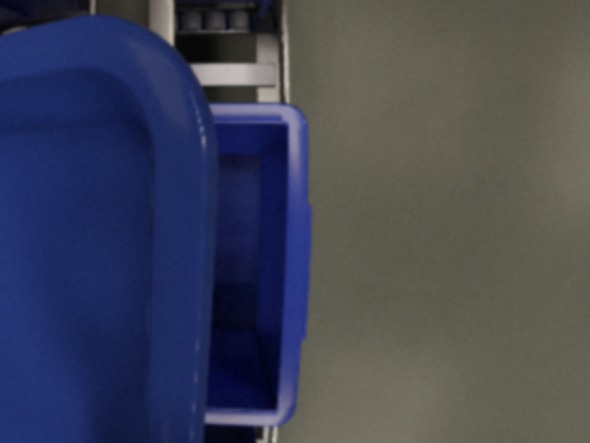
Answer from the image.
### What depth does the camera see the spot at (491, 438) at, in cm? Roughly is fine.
Looks like 92 cm.

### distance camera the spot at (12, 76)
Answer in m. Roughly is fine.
0.11 m from the camera.

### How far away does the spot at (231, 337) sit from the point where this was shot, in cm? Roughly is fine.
71 cm from the camera.

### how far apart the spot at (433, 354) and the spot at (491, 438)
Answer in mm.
It comes to 217 mm.

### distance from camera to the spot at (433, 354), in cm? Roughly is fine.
92 cm.

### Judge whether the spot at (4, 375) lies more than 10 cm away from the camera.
yes

